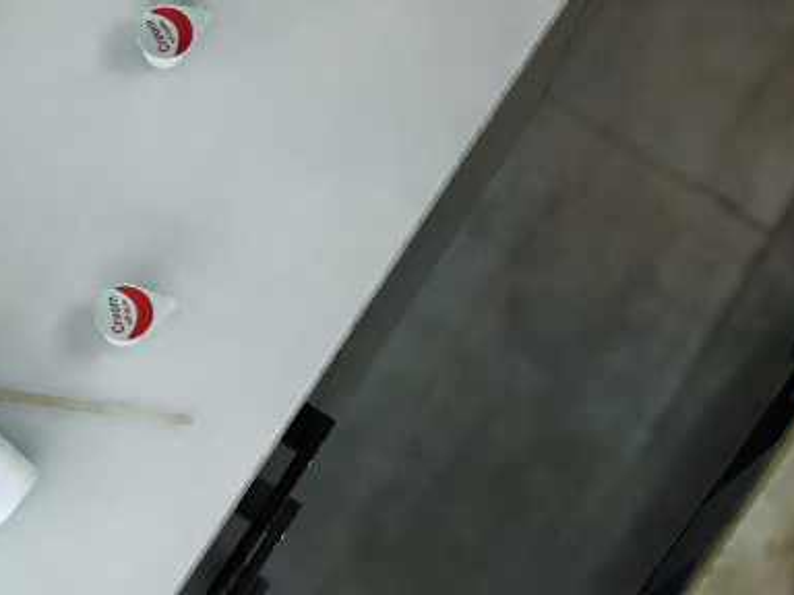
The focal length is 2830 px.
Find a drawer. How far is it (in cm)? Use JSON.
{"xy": [309, 418], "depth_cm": 173.1}
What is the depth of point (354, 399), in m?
2.53
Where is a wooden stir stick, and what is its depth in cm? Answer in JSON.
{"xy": [143, 416], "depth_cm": 160.1}
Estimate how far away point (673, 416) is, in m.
2.56
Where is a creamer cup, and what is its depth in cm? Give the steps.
Position in the image: (158, 38)
Endpoints: (147, 59), (183, 6)
Size in pixels = √((183 − 147)² + (59 − 6)²) = 64 px
Actual size ≈ 3.8 cm
Depth = focal length × actual size ÷ size in pixels = 2830 × 3.8 ÷ 64 = 168.0 cm
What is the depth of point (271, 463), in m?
2.01
